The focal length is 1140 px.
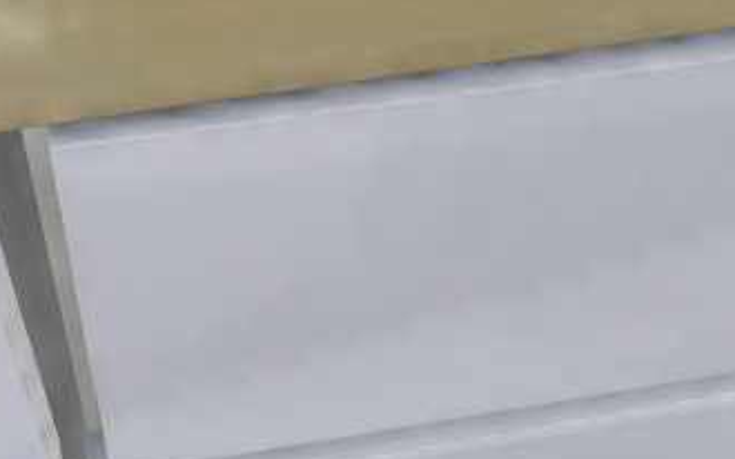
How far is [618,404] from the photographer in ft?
0.96

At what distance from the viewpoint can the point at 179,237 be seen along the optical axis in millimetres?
166

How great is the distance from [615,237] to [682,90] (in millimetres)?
44

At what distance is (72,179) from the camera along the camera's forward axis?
14.5 centimetres

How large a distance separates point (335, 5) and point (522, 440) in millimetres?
188

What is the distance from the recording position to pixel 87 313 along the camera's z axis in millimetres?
181

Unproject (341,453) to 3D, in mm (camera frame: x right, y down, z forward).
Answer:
(-6, 54, 275)

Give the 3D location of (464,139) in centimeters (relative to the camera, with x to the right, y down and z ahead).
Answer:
(1.3, -1.2, 16.2)

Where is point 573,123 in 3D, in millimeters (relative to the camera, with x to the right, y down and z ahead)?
(28, -14, 165)

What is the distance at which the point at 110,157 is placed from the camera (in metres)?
0.14

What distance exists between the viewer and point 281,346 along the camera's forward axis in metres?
0.21

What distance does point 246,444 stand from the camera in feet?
0.85

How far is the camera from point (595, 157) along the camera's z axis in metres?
0.18

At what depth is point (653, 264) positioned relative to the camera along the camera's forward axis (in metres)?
0.22
